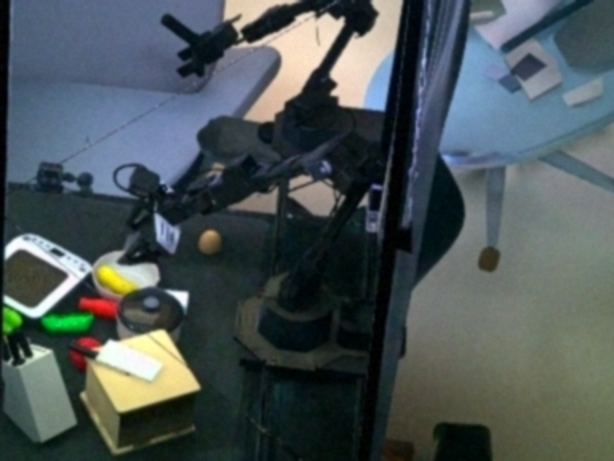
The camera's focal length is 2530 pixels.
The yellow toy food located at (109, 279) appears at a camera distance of 14.6 feet.
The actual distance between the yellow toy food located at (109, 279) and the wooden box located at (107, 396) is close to 1.2 feet.
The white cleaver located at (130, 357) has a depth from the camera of 13.8 feet.
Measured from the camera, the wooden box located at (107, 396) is 13.6 feet away.
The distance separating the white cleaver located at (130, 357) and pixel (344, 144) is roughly 1.7 feet.
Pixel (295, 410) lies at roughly 14.1 feet from the camera.
